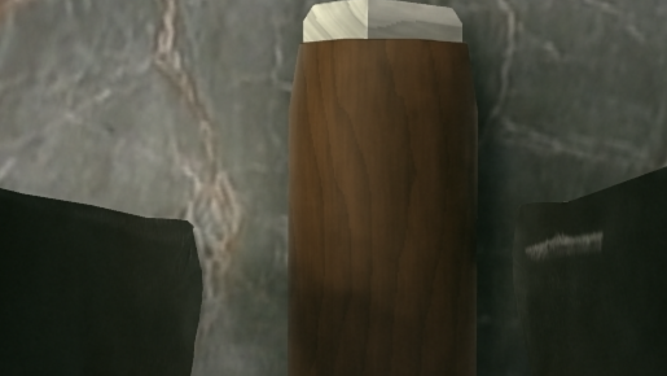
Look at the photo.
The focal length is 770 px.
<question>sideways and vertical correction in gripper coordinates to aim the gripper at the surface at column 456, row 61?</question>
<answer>14 millimeters right, 14 millimeters up.</answer>
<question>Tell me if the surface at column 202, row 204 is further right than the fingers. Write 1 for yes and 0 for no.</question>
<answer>0</answer>
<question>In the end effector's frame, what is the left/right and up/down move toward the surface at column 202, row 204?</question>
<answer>27 millimeters left, 17 millimeters down.</answer>
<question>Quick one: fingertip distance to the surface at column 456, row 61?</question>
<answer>About 23 millimeters.</answer>
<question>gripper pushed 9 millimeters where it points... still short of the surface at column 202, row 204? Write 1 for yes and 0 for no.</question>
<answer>1</answer>
